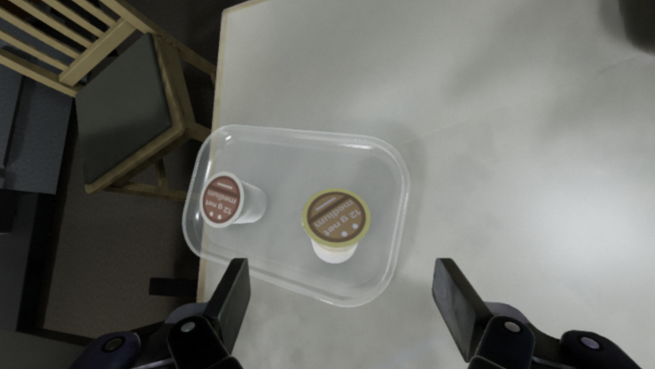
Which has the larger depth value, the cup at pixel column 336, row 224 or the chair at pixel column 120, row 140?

chair

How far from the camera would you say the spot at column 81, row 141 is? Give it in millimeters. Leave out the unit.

959

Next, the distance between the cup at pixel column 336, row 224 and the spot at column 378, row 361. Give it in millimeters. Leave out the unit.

119

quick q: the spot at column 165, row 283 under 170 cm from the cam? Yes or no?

Yes.

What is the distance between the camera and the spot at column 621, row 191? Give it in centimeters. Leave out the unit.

19.0

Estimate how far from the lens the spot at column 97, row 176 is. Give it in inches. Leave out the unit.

35.6

